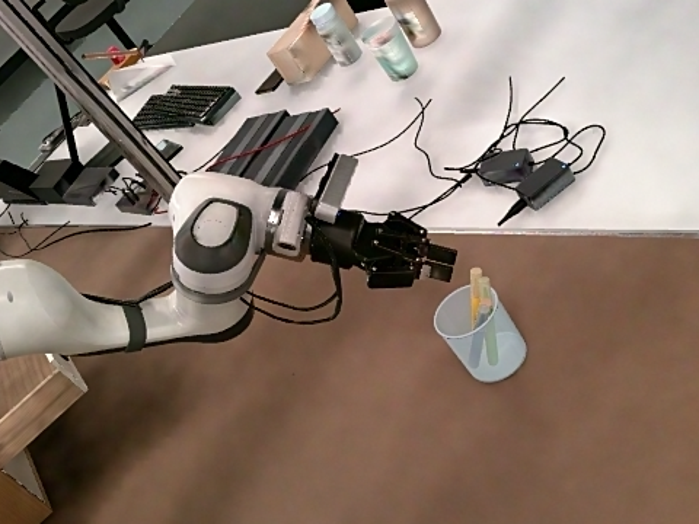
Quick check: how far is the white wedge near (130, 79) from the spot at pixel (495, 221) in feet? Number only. 5.4
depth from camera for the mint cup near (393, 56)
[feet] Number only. 6.2
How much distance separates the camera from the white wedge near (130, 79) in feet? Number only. 9.1
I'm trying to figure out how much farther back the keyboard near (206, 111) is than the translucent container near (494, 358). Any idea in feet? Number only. 3.6
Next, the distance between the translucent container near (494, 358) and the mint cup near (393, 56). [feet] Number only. 3.0
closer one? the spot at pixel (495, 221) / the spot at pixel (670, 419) spot at pixel (670, 419)
